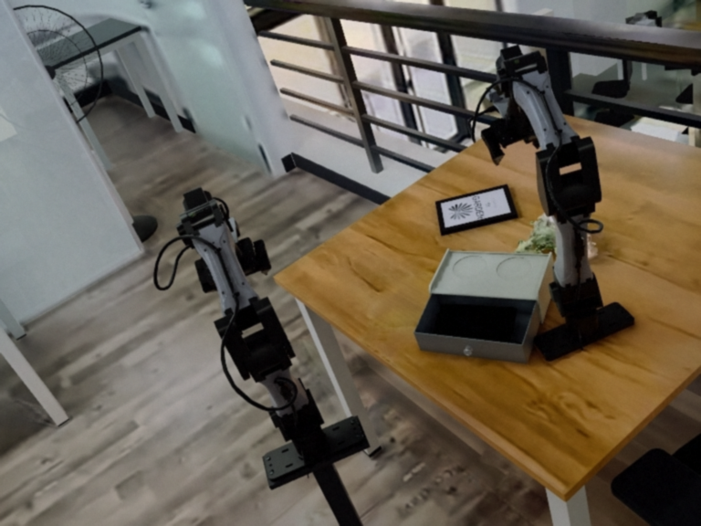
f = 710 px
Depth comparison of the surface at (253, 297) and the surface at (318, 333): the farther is the surface at (318, 333).
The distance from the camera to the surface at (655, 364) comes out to 134cm.
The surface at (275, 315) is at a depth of 108cm.
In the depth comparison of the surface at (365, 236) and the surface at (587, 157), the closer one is the surface at (587, 157).
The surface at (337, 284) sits 183cm from the camera.
